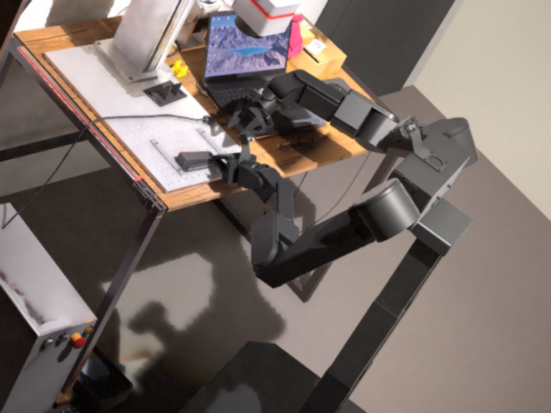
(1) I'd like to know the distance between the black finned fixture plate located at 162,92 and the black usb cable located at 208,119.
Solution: 0.15 metres
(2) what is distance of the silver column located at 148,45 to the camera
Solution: 4.49 metres
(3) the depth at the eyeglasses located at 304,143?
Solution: 4.65 metres
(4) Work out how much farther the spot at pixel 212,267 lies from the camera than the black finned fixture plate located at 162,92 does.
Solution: 0.82 metres
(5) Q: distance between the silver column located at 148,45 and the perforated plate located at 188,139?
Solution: 0.29 metres
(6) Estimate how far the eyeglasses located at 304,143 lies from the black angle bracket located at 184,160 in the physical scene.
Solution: 0.48 metres
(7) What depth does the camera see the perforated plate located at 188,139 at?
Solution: 4.42 metres
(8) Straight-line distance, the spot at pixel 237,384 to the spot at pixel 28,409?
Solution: 0.58 metres
